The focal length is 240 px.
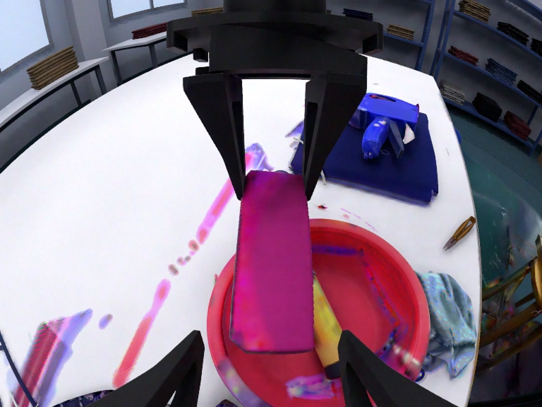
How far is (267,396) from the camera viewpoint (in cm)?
13.2

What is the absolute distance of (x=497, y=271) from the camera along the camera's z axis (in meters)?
0.970

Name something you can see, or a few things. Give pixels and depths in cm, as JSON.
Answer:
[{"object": "pink rectangular block", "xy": [258, 304], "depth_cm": 9.7}, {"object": "thread snips", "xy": [458, 234], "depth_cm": 25.8}, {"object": "wooden stool", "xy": [533, 268], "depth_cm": 41.0}]

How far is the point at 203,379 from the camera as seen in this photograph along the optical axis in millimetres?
168

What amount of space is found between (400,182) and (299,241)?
0.898 ft

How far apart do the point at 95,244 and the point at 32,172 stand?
389 millimetres

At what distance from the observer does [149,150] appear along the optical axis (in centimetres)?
39.6

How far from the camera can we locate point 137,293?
22.0cm

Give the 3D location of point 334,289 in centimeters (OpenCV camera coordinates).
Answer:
(6.5, 8.7, 22.7)

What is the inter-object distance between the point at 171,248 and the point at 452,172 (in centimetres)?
48.6

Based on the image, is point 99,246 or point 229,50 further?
point 99,246

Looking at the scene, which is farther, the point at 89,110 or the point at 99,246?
the point at 89,110

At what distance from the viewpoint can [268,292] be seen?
10.1cm

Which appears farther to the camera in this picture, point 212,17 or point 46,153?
point 46,153

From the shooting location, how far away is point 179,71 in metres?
0.746

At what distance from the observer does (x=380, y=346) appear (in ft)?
0.587

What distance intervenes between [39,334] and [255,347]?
307mm

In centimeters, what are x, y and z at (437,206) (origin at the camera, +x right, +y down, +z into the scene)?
(25.5, 0.5, 30.5)
